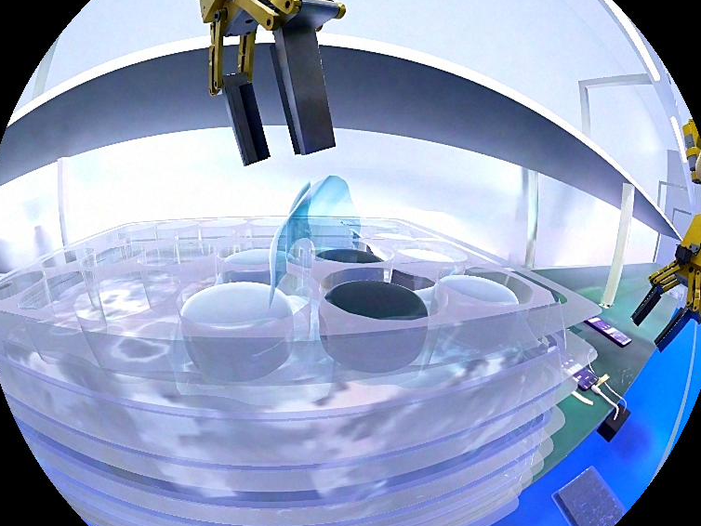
The white post at pixel x=627, y=222 appears at a camera distance of 48.7cm.
The containers at pixel x=435, y=256 appears at a camera distance of 20.7cm.
The spot at pixel x=432, y=93 appears at a camera distance of 33.9cm.
The spot at pixel x=404, y=81 appears at a camera distance of 30.8cm.
The spot at pixel x=184, y=88 appears at a camera distance of 28.6cm.
The spot at pixel x=474, y=83 appears at a camera distance of 26.6cm.
The range from the camera to the spot at pixel x=337, y=64 is 26.9cm.
